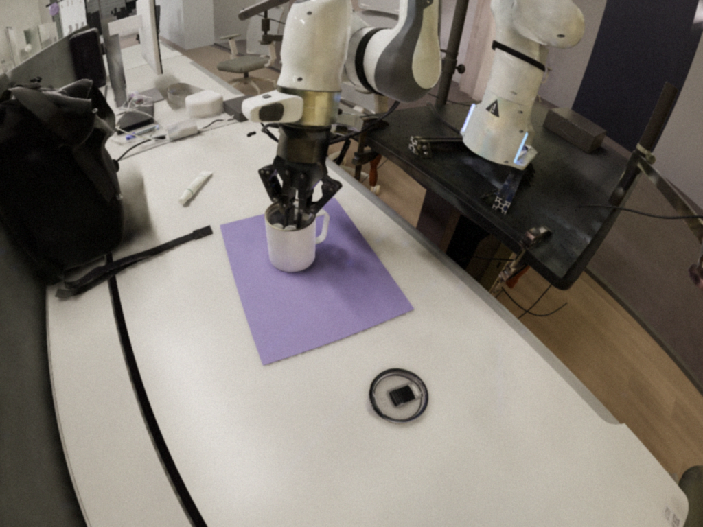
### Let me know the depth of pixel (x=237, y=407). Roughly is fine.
around 40 cm

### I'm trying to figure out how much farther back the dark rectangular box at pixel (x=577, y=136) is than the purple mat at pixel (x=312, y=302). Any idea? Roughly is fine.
around 42 cm

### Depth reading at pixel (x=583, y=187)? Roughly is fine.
around 75 cm

